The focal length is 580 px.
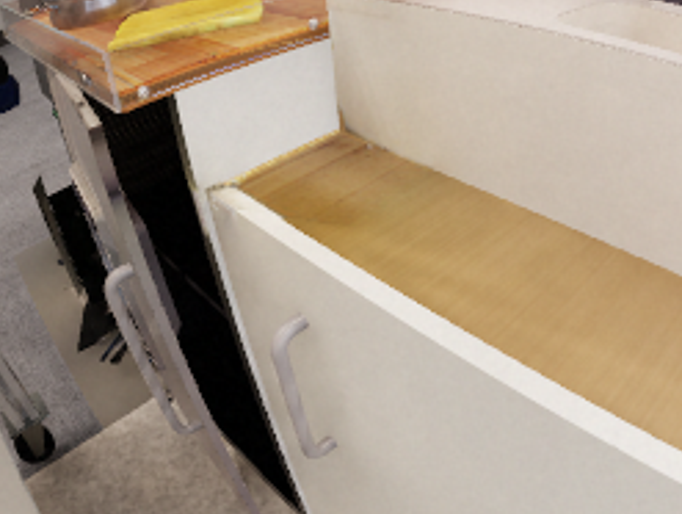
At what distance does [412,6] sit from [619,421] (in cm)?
23.1

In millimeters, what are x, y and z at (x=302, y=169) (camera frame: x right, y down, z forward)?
(-25, -54, 360)

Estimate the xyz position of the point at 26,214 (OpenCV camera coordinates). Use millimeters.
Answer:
(-782, -90, 1291)

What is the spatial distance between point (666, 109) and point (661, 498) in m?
0.16

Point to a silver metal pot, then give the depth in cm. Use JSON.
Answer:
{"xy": [89, 9], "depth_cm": 42.7}

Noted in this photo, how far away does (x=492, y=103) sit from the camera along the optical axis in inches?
11.13

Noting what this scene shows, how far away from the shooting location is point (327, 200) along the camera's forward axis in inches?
12.92

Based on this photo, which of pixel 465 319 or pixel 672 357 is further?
pixel 465 319

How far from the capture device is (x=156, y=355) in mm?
536

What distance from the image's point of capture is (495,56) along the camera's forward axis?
0.874 feet

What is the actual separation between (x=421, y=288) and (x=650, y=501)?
0.441 ft

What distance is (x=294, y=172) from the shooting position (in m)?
0.36

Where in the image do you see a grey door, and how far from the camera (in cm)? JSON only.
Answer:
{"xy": [136, 266], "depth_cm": 35.4}

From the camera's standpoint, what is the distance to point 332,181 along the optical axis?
345 millimetres

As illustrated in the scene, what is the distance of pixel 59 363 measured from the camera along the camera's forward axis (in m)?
0.88

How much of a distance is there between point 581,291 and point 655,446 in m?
0.09

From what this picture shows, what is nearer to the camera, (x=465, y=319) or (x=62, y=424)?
(x=465, y=319)

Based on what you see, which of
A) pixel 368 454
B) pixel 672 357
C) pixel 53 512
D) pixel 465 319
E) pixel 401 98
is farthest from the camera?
pixel 53 512

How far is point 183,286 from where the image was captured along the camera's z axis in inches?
32.80
